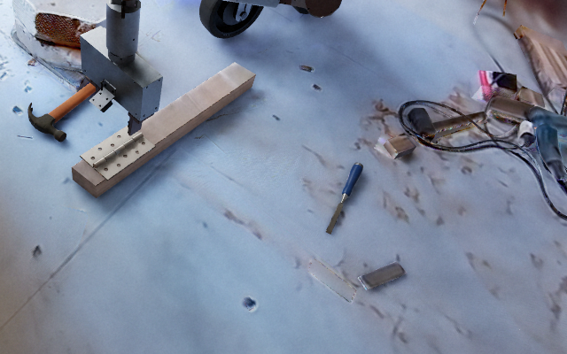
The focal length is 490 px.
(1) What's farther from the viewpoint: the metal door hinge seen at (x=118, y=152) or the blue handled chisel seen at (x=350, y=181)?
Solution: the blue handled chisel
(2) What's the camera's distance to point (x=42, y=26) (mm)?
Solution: about 1030 millimetres
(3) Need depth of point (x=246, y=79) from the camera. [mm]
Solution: about 1215 millimetres
